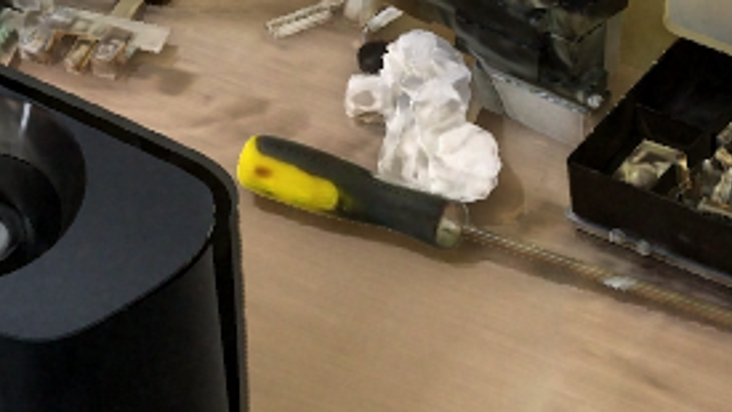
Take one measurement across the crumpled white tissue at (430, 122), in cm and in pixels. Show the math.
True size ≈ 5.0 cm
Endpoints: (381, 151), (478, 95)
Apparent size = √((478 − 381)² + (151 − 95)²) = 112 px
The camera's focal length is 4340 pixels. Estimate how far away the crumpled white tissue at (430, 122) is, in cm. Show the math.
Depth = focal length × true size ÷ apparent size = 4340 × 5.0 ÷ 112 = 193.8 cm
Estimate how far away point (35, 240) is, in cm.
159.4
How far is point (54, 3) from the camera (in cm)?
195.9
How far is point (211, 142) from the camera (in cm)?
190.0
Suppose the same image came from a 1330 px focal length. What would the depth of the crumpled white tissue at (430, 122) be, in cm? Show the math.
Depth = focal length × true size ÷ apparent size = 1330 × 5.0 ÷ 112 = 59.4 cm
